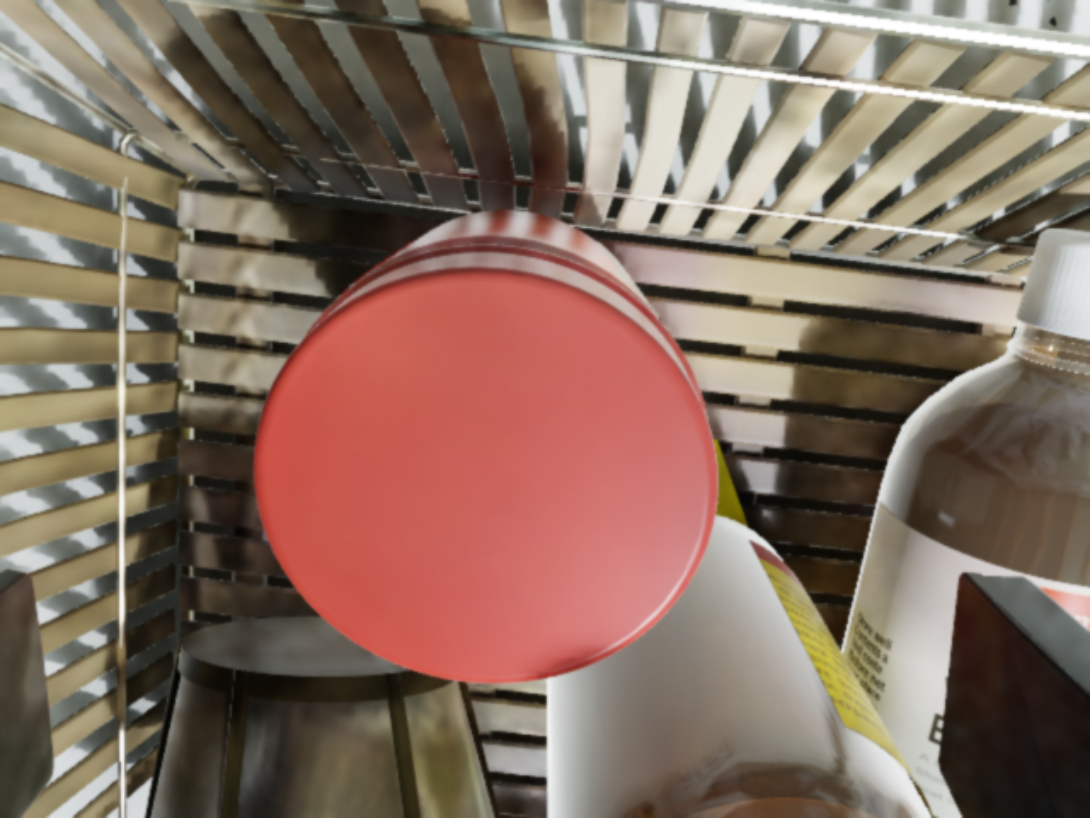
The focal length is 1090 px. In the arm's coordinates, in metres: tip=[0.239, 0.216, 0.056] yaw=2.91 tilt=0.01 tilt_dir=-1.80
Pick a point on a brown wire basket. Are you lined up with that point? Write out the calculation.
Brown wire basket: pixel (666, 84)
Spot straight below the gripper: (509, 518)
Error right in the image ~ 0.027 m
Error up in the image ~ 0.063 m
Image right, in the arm's axes = (cos(yaw), sin(yaw)) = (cos(2.91), sin(2.91)) = (-0.973, 0.230)
Image up, in the arm's axes = (-sin(yaw), cos(yaw)) = (-0.230, -0.973)
Move = error right * image right + error up * image up = 0.027 * (-0.973, 0.230) + 0.063 * (-0.230, -0.973) = (-0.041, -0.055) m
Goal = tip + move = (0.239, 0.216) + (-0.041, -0.055) = (0.198, 0.161) m
Length of the move = sqrt((-0.041)**2 + (-0.055)**2) = 0.069 m
Lined up (within 0.02 m)? 0.069 >= 0.02, so no
